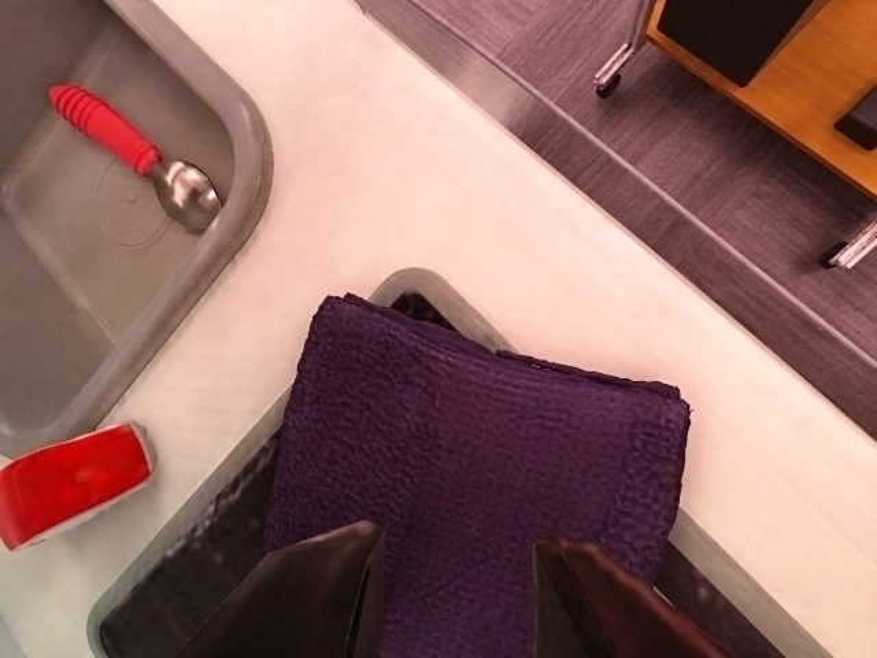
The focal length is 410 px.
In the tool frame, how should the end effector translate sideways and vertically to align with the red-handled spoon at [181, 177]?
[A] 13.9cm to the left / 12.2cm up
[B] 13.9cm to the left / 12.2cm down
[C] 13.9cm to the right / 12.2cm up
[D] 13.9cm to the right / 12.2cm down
[A]
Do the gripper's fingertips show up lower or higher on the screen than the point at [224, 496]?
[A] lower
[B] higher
[A]
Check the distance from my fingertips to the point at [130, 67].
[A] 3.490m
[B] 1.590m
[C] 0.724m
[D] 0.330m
[D]
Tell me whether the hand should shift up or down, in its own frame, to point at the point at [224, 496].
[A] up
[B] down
[B]
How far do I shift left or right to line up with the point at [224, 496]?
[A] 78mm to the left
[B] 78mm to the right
[A]
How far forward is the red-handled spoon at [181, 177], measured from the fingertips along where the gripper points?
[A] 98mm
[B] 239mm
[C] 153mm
[C]
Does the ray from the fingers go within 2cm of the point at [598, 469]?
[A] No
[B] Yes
[A]
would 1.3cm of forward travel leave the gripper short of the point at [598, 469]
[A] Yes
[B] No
[A]
